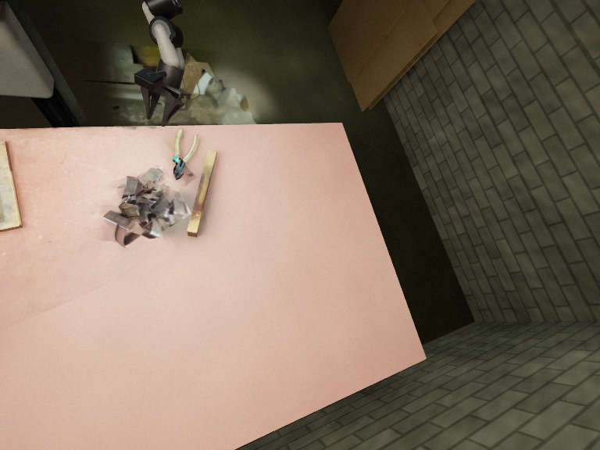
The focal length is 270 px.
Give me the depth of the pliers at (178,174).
Around 0.765 m
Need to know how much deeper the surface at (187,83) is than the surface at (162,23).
Around 1.387 m
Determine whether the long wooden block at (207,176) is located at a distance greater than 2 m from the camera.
No
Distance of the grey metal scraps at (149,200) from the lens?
Around 0.703 m
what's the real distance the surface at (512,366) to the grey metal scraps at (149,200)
Around 1.671 m
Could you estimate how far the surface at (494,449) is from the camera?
Around 0.802 m
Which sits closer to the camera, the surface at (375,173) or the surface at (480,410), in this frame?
The surface at (480,410)
